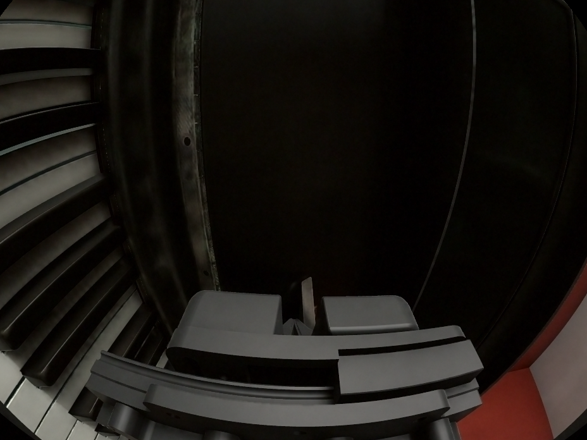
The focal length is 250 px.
the piano at (548, 301) depth estimate - 245 mm
sensor-to-point at (118, 26) distance - 70 mm
further back: the point at (185, 233) or the point at (562, 236) - the point at (562, 236)
excess range of the point at (484, 342) relative to the point at (121, 13) - 261 mm
